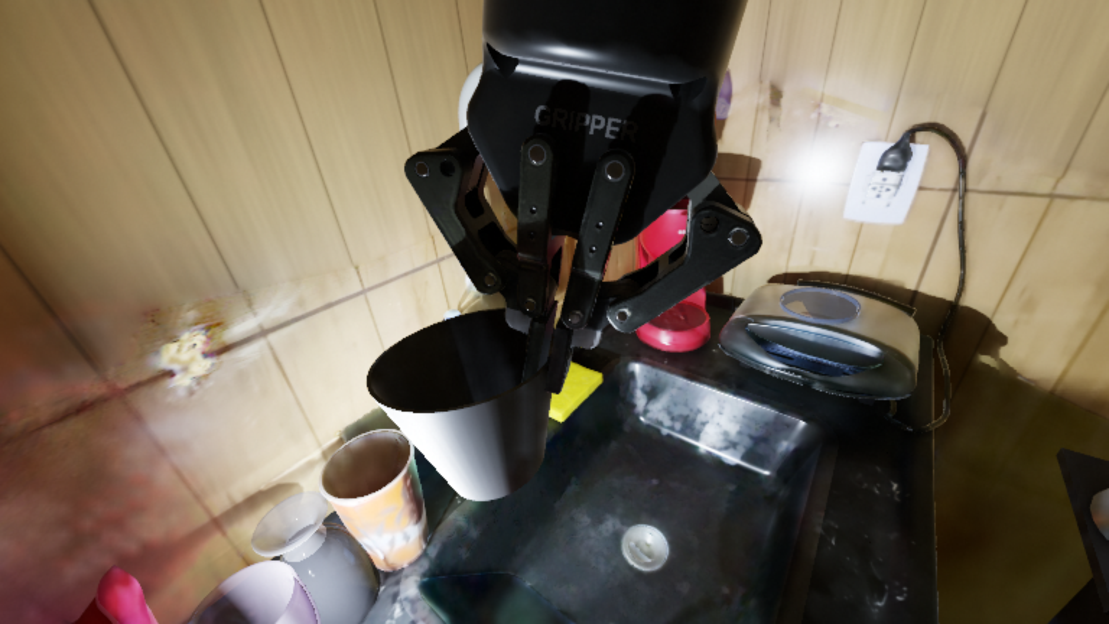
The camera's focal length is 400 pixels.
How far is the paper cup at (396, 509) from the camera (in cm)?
42.2
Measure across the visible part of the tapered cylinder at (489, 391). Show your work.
True size: about 9.7 cm
Endpoints: (429, 325), (544, 453)
Size in the image = sqrt((544 - 429)^2 + (453 - 325)^2) = 172 px
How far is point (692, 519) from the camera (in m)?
0.541
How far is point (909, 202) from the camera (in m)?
0.589
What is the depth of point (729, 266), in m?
0.133
